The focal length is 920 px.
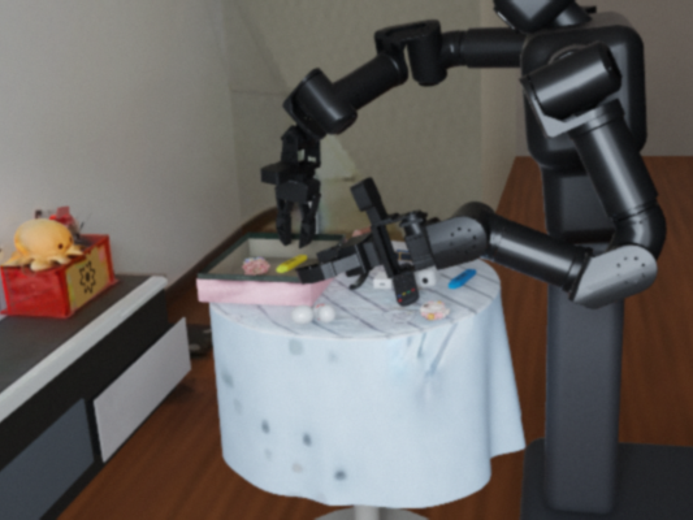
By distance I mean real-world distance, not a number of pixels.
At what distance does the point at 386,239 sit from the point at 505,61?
1.805 feet

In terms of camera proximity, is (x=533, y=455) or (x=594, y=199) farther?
(x=533, y=455)

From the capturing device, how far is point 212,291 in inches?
72.90

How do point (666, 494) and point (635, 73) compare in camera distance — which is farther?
point (666, 494)

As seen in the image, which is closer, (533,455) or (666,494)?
(666,494)

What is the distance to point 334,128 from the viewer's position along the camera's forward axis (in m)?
1.871

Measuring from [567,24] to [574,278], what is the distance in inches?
18.49

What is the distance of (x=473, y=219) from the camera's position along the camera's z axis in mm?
1464

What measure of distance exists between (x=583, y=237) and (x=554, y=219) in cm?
6.0

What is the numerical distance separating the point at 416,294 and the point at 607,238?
1.196 ft

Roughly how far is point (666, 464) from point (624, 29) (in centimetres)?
99.5

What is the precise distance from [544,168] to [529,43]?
22.5 centimetres

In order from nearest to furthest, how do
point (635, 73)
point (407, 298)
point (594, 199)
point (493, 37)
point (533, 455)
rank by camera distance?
1. point (635, 73)
2. point (594, 199)
3. point (407, 298)
4. point (493, 37)
5. point (533, 455)

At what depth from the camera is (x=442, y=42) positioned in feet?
6.408

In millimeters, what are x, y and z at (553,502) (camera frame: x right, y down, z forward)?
(418, 491, 1881)

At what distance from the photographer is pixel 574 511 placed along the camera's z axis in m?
1.873

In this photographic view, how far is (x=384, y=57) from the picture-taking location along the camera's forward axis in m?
1.941

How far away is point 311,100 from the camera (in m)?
1.866

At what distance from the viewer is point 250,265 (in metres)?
1.978

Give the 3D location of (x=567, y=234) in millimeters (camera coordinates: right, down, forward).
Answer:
(397, -46, 1670)

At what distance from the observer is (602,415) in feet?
5.887

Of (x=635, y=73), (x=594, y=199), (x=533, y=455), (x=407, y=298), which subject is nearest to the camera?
(x=635, y=73)

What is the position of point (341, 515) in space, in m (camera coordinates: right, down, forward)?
(-0.013, 0.636, 2.296)
